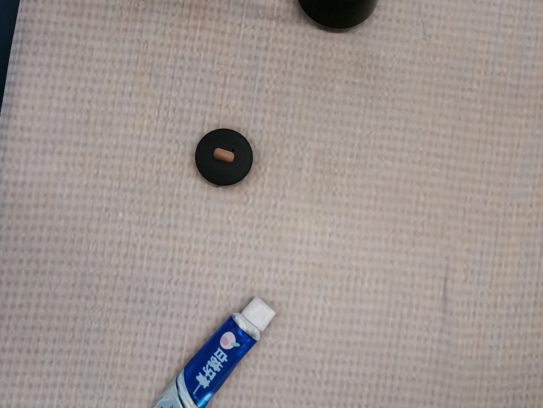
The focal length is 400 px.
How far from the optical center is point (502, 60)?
0.481 m

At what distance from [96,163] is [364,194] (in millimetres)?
296

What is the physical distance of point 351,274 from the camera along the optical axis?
45.4 cm

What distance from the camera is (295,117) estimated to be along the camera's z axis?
455 millimetres

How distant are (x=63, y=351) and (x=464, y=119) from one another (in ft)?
1.684

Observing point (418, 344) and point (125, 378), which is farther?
point (418, 344)

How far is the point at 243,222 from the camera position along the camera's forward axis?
44.5cm

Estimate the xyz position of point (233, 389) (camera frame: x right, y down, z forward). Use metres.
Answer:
(-0.041, 0.200, 0.437)

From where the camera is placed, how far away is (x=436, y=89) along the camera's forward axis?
47.2 cm

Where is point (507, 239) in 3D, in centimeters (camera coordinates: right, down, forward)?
(27.6, 4.2, 47.3)

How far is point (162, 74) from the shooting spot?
0.443m

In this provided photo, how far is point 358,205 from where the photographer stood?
45.8 cm

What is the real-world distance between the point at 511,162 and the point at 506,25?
0.165 m

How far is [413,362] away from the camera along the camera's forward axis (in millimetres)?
457

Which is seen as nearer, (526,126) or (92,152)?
(92,152)

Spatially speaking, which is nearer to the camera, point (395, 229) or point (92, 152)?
point (92, 152)

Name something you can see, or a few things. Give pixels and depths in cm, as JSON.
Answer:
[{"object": "black lid", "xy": [218, 159], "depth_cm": 42.2}]

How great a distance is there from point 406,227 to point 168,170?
0.904 ft
